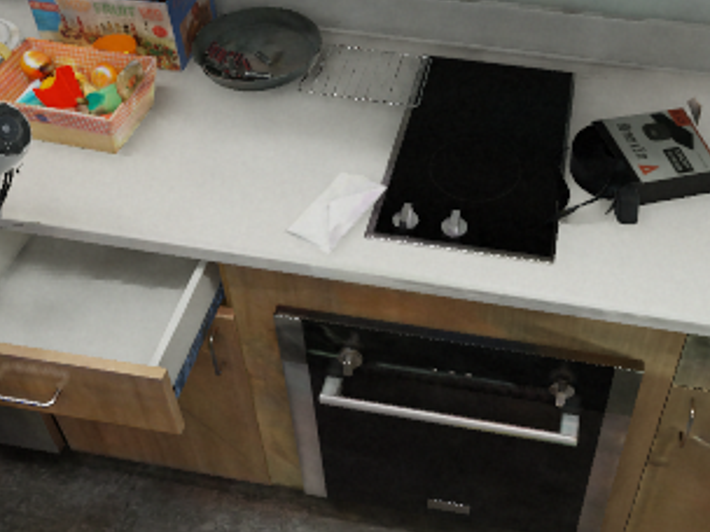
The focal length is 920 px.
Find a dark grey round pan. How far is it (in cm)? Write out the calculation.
Position in the image: (300, 38)
Opposite edges: (192, 49), (319, 49)
Size in pixels = 319 - 192 = 127 px
Real size: about 24.3 cm
Distance from the camera = focal length * real size / size in pixels = 920 * 24.3 / 127 = 176.0 cm
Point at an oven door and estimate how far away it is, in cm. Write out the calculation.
Position in the image: (374, 458)
Opposite edges: (294, 428), (613, 481)
Size in pixels = sqrt((613 - 294)^2 + (481 - 428)^2) = 323 px
Real size: about 60.0 cm
Distance from the camera = focal length * real size / size in pixels = 920 * 60.0 / 323 = 170.9 cm
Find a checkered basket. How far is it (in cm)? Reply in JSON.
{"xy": [138, 99], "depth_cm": 160.0}
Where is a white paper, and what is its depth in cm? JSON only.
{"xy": [351, 197], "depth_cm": 149.8}
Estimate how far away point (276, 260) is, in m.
1.417
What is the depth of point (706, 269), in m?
1.418
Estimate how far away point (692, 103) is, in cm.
161.7
